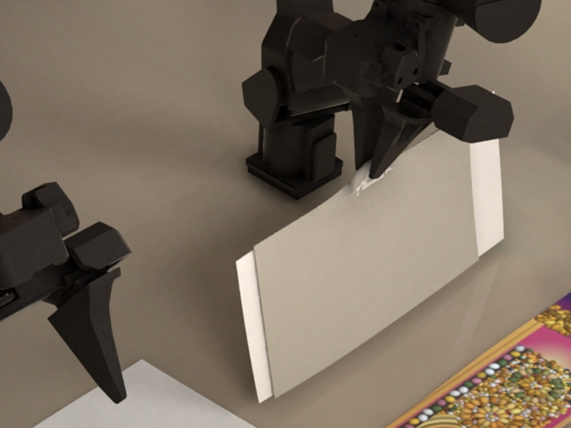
The camera sees the point at [278, 87] at a depth of 208 cm.
Of the point at [280, 369] and the point at [42, 202], the one nearer the lens is the point at [42, 202].
From the lens, the point at [466, 249] is about 205 cm away.
The camera sees the point at [450, 159] at a depth of 201 cm.
The depth at the point at [366, 337] is 198 cm.
The actual distance between the point at [278, 87] and the point at [466, 249] is close to 21 cm.
The point at [325, 238] lies at roughly 191 cm from the camera.
